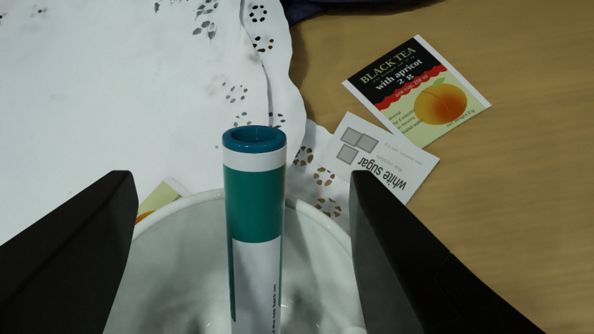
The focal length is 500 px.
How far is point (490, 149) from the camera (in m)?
0.268
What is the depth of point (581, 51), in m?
0.294
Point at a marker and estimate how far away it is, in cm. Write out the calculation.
Location: (246, 233)
Edges: (226, 229), (283, 229)
Size in pixels = 283 − 226 = 57 px
Actual size ≈ 1.8 cm
Depth = focal length × actual size / size in pixels = 500 × 1.8 / 57 = 15.8 cm
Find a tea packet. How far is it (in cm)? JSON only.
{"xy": [433, 88], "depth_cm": 28.7}
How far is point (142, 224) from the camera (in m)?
0.167
